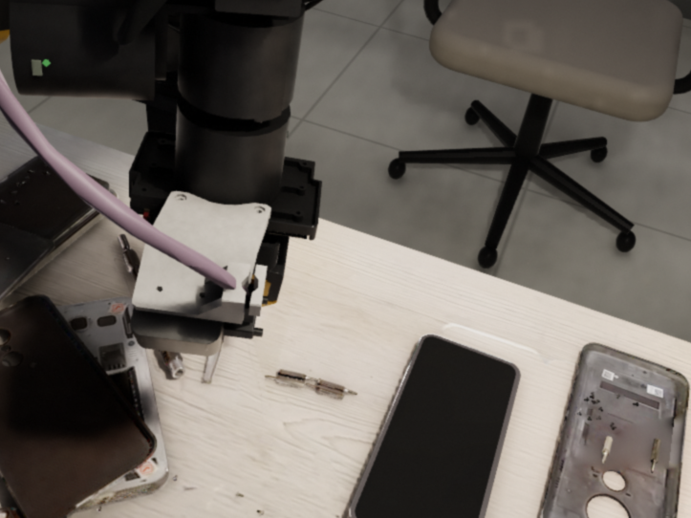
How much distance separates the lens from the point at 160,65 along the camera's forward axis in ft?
1.15

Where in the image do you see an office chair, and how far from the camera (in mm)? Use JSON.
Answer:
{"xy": [630, 42], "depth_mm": 1501}

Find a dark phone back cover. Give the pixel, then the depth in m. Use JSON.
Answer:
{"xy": [22, 412], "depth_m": 0.459}

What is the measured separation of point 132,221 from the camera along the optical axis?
0.30 meters

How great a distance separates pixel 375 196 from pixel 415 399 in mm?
1359

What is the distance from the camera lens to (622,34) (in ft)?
4.99

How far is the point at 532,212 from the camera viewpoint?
6.037 ft

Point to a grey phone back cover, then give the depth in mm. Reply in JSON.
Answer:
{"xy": [572, 499], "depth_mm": 458}

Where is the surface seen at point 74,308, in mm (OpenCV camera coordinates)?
(-177, 32, 519)

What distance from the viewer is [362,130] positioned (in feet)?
6.63

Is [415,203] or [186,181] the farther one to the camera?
[415,203]

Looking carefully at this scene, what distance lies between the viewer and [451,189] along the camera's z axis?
187.5 centimetres

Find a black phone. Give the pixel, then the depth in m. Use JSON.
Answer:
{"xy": [441, 482], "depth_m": 0.451}

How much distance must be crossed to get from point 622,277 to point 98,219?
1370 mm

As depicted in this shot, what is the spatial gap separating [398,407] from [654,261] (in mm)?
1436

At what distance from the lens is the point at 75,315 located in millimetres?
515

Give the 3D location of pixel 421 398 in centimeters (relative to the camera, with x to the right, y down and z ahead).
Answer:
(4.8, 8.6, 49.1)

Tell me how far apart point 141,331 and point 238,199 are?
8.3 centimetres

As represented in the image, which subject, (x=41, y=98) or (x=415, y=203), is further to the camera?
(x=41, y=98)

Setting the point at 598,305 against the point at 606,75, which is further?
the point at 598,305

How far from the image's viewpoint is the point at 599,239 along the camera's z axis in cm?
179.2
